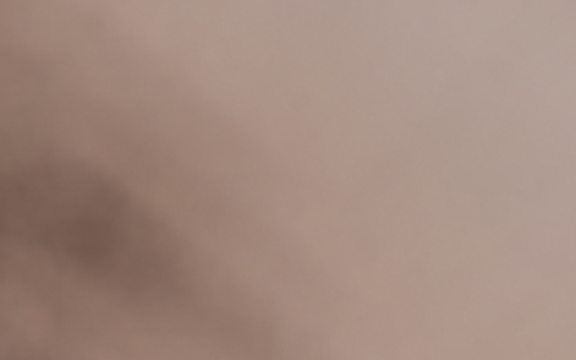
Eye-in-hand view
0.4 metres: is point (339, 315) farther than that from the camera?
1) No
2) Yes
1
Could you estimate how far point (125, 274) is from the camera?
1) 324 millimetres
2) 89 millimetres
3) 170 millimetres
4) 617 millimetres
1
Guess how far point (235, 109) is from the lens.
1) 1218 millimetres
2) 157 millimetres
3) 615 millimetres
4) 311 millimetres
4
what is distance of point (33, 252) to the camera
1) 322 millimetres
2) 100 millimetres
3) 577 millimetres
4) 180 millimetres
1
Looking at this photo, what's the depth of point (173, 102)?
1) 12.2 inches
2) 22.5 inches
1
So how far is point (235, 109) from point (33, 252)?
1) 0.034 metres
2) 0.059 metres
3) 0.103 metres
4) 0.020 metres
3
